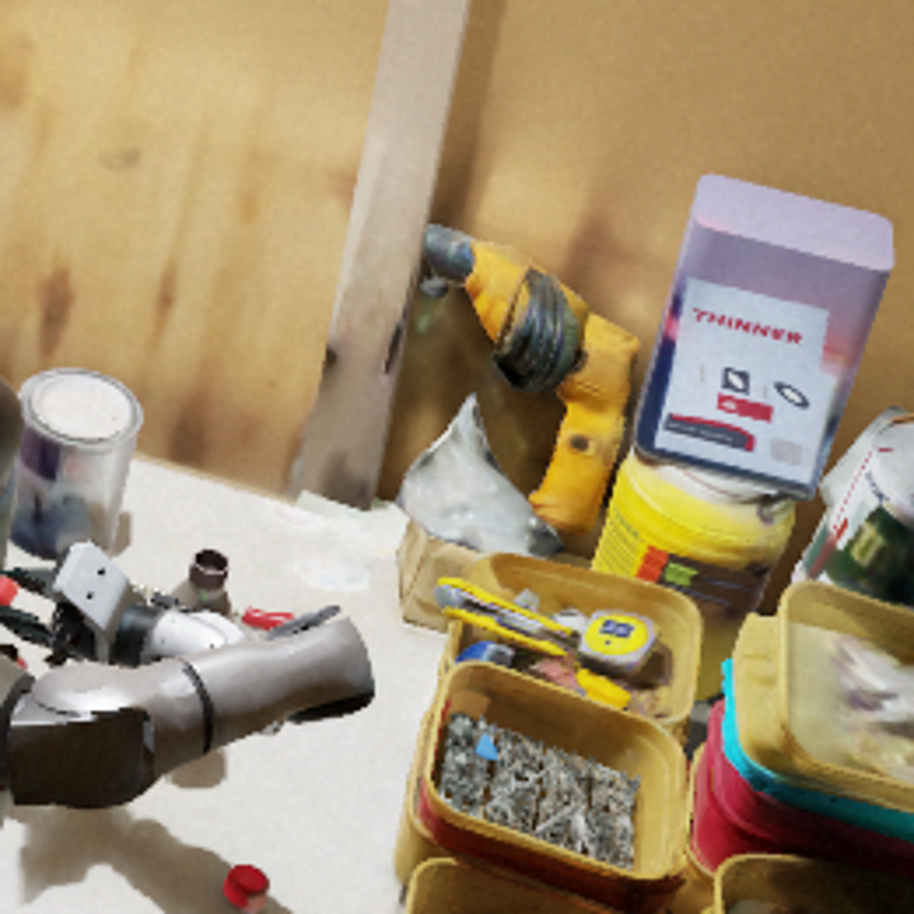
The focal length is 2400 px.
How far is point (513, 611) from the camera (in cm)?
201.5
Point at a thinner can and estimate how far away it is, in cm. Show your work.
Pixel: (737, 313)
Opposite edges: (724, 479), (802, 196)
Apparent span = √((802 - 724)² + (479 - 196)²) = 294 px
Actual span ≈ 24.6 cm
Depth = focal length · actual span / apparent span = 2400 · 24.6 / 294 = 200.8 cm
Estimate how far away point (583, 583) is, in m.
2.062
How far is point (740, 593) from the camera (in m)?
2.077
